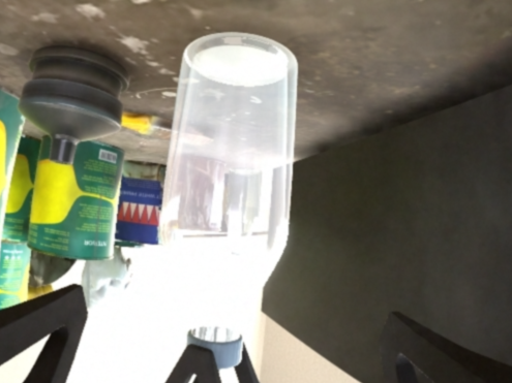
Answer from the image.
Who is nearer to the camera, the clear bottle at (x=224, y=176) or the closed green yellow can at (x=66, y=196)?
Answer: The closer one is the clear bottle.
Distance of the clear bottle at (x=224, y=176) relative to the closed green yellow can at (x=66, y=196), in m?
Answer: It's about 0.469 m.
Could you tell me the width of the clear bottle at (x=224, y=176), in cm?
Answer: The clear bottle at (x=224, y=176): about 6.4 cm.
